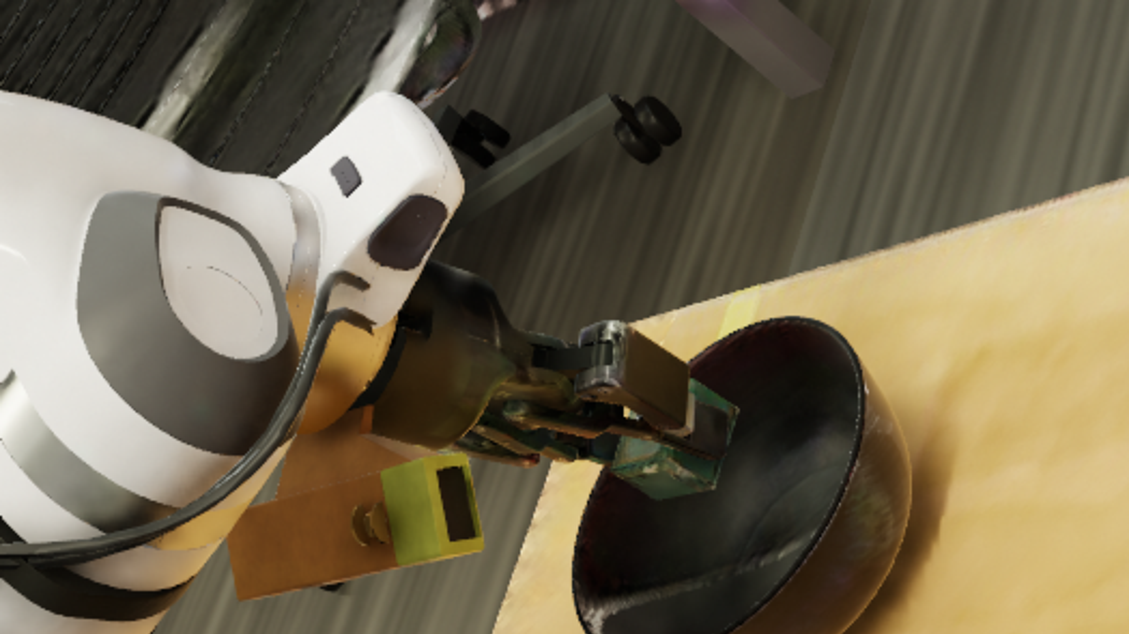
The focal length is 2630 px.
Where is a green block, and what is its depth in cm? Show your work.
Position in the image: (691, 476)
Edges: (612, 460), (715, 485)
Apparent size = sqrt((715 - 612)**2 + (485 - 460)**2) = 106 px
True size ~ 4.7 cm
Distance = focal length * true size / apparent size = 2630 * 4.7 / 106 = 116.6 cm
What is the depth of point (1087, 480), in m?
1.052
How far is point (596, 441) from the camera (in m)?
1.110
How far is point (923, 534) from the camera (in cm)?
110.9
